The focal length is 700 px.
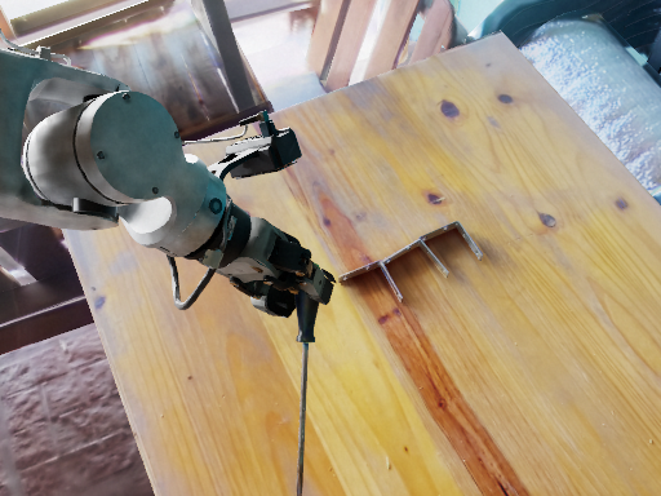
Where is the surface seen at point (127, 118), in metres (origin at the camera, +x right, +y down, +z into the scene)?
(-0.135, -0.086, 0.465)

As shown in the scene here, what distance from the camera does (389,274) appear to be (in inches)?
35.03

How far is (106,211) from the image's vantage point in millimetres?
490

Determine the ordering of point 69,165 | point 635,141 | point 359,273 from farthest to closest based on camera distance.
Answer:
point 635,141 > point 359,273 > point 69,165

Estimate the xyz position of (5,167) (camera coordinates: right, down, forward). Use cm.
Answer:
(-20.1, -5.0, 43.2)

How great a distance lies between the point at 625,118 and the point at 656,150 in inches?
3.03

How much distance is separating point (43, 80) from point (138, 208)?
0.128m

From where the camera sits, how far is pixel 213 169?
60.5 centimetres

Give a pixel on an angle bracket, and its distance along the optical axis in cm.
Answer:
(425,249), 91.7 cm

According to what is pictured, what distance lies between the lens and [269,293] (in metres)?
0.658

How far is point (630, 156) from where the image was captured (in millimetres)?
1140

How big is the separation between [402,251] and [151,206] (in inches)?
17.04

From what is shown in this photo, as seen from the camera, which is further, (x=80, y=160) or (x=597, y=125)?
(x=597, y=125)

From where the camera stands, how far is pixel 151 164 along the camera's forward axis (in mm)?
477

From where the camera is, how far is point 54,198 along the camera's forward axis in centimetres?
50.2

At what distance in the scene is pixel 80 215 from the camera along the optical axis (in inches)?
18.44

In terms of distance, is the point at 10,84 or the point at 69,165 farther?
the point at 69,165
